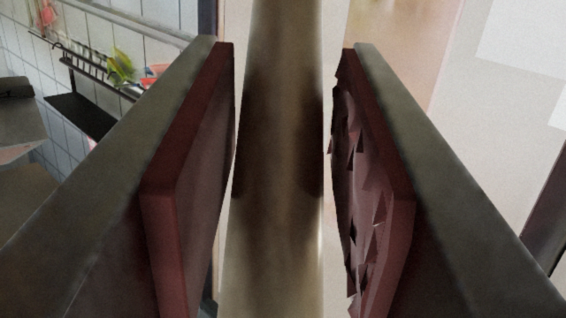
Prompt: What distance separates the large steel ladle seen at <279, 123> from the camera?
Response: 6.5 cm.

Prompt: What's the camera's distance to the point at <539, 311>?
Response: 2.4 cm.

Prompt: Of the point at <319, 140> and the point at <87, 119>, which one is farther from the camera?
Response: The point at <87, 119>.

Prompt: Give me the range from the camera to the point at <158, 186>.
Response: 3.5 cm.

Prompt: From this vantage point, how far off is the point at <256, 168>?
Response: 6.3 cm.

